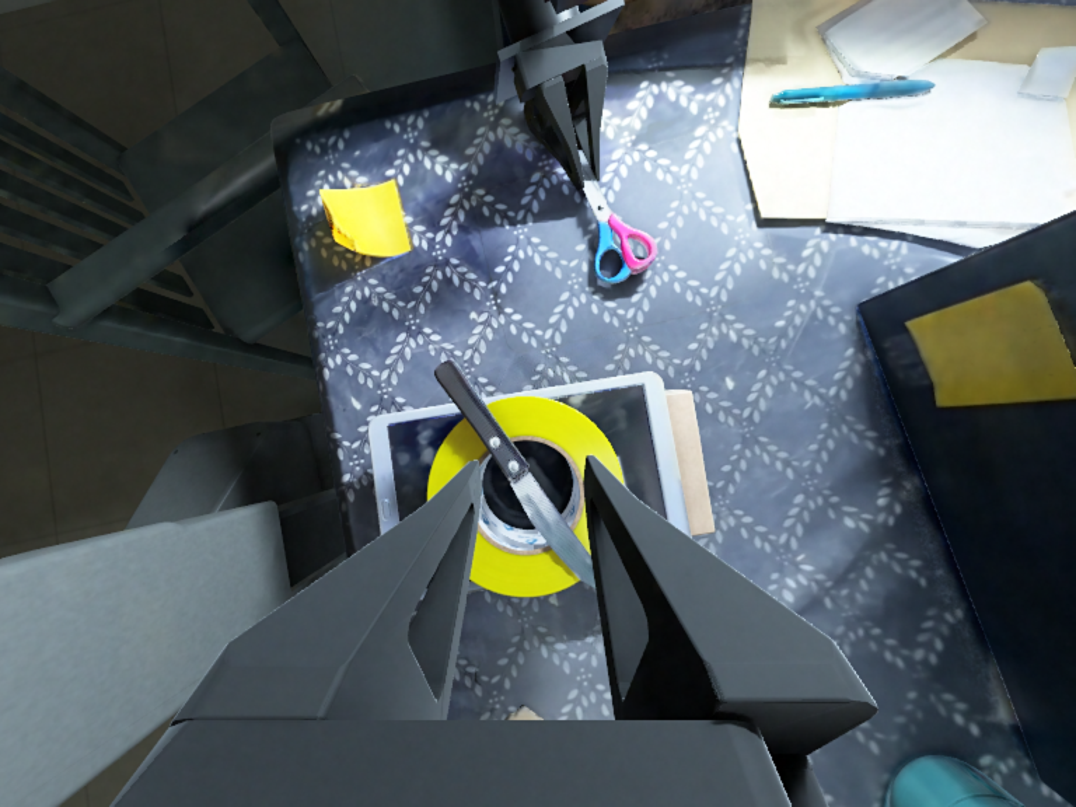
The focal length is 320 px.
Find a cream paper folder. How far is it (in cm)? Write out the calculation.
Position in the image: (788, 189)
Edge pixels: (739, 103), (837, 111)
Span in pixels = √((837 - 739)² + (111 - 103)²) = 98 px
Physical span ≈ 9.3 cm
Distance from the camera = focal length · physical span / span in pixels = 320 · 9.3 / 98 = 30.4 cm
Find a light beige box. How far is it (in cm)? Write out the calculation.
Position in the image: (688, 454)
Edge pixels: (678, 389), (703, 534)
Span in pixels = √((703 - 678)² + (534 - 389)²) = 147 px
Physical span ≈ 12.4 cm
Distance from the camera = focal length · physical span / span in pixels = 320 · 12.4 / 147 = 27.0 cm
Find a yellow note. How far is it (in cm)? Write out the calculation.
Position in the image: (1037, 359)
Edge pixels: (974, 298), (1009, 403)
Span in pixels = √((1009 - 974)² + (403 - 298)²) = 111 px
Physical span ≈ 7.5 cm
Distance from the camera = focal length · physical span / span in pixels = 320 · 7.5 / 111 = 21.6 cm
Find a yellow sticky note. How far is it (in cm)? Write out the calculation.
Position in the image: (366, 209)
Edge pixels: (330, 229), (401, 212)
Span in pixels = √((401 - 330)² + (229 - 212)²) = 73 px
Physical span ≈ 6.9 cm
Distance from the camera = focal length · physical span / span in pixels = 320 · 6.9 / 73 = 30.2 cm
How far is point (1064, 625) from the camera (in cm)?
22.3
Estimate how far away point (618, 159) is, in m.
0.315
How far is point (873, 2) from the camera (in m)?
0.305
